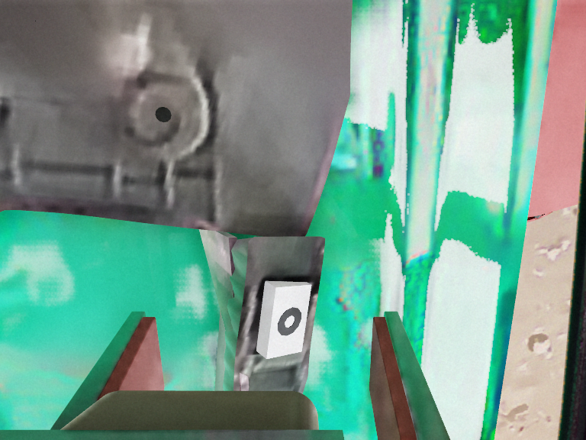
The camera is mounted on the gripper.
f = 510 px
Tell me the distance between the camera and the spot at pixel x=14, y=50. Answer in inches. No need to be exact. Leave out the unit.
4
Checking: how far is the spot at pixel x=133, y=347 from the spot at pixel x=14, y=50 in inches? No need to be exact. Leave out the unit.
3
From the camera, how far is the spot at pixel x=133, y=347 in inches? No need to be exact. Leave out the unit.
5
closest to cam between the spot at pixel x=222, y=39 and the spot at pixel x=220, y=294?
spot at pixel x=222, y=39
